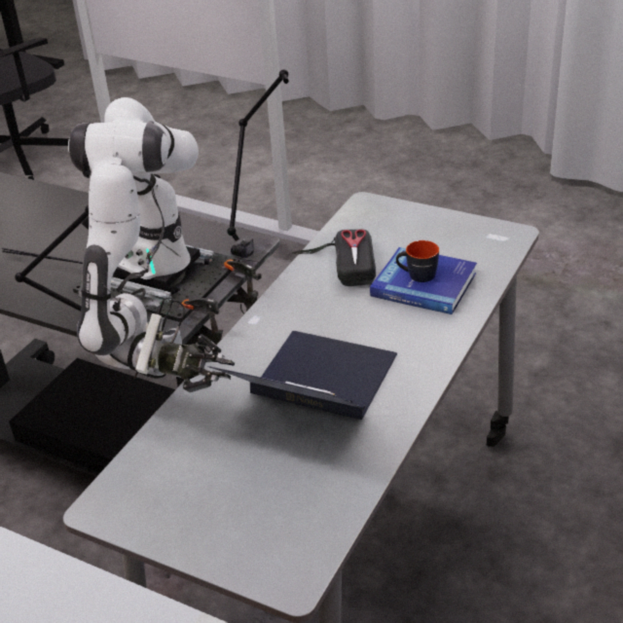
Operator: Estimate depth: the black zippered case at pixel 347,265. [m] Roughly is fine. Reply in plain English.
Robot: By my estimate, the black zippered case at pixel 347,265 is 2.8 m from the camera.
Operator: Is it the spot at pixel 391,541 or the dark blue binder at pixel 352,391 that's farther from the camera? Reply in plain English.
Robot: Out of the spot at pixel 391,541 and the dark blue binder at pixel 352,391, the one further from the camera is the spot at pixel 391,541.
Operator: Depth of the spot at pixel 572,418 from the viewer, in m? Roughly is fine. Reply in plain English.
Robot: The distance from the camera to the spot at pixel 572,418 is 3.4 m.
Operator: Could you estimate how far the spot at pixel 477,383 is from the camera, in m? Roughly is fine. Reply in plain English.
Robot: The spot at pixel 477,383 lies at roughly 3.6 m from the camera.
